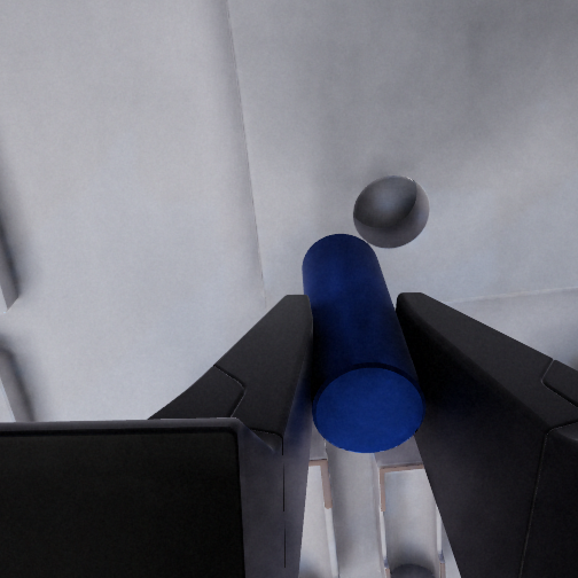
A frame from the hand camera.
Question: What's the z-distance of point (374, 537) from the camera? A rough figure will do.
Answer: Around 8 inches

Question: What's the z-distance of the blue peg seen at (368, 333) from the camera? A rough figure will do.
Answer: Around 4 inches

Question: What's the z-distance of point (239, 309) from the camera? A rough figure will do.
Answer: Around 7 inches

